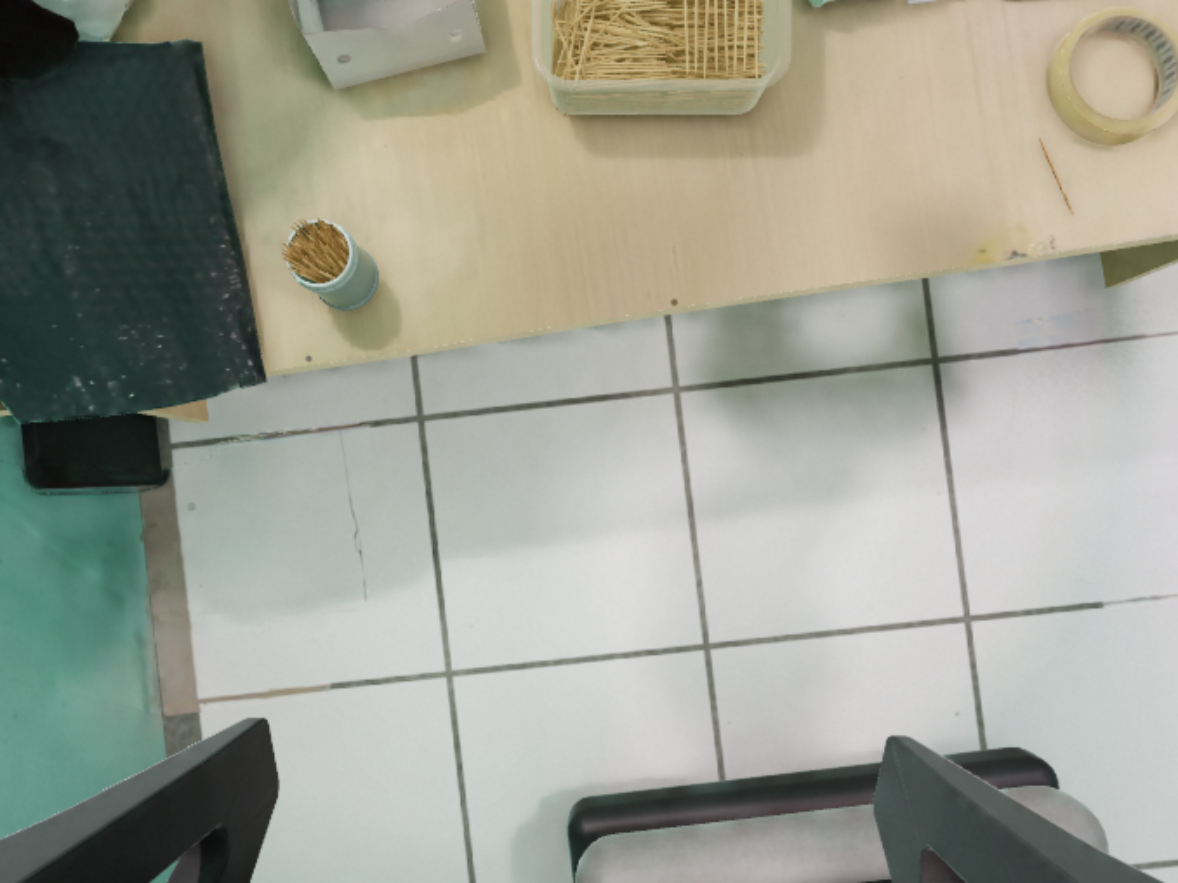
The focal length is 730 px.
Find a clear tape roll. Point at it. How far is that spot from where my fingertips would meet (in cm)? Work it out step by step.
Where the fingertips would meet: pixel (574, 759), depth ~ 10.8 cm
Clear tape roll: pixel (1121, 131), depth ~ 51.7 cm
Forward = object depth - fingertip depth = 51.7 - 10.8 = 40.9 cm
Right of the fingertips ~ 38.5 cm
Down from the fingertips ~ -29.1 cm
Distance = sqrt(forward**2 + right**2 + down**2) = sqrt(40.9**2 + 38.5**2 + (-29.1)**2) = 63.3 cm
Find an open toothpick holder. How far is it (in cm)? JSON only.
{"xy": [362, 280], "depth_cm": 51.6}
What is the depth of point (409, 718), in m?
0.824
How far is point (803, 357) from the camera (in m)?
0.822
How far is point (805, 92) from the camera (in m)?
0.540
